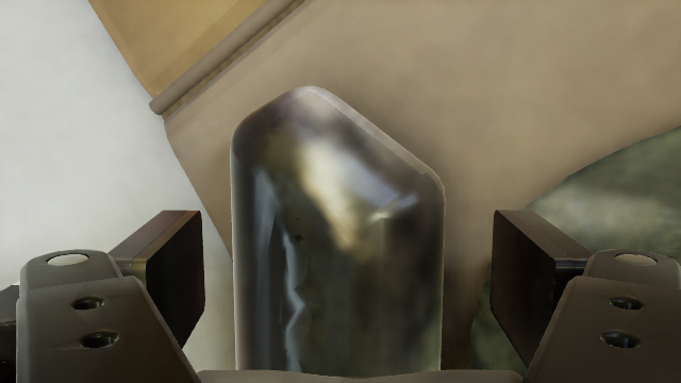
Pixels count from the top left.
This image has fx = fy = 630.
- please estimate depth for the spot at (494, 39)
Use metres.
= 0.159
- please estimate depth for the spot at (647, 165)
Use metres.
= 0.136
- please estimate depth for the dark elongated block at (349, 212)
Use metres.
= 0.135
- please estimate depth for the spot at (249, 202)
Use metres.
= 0.144
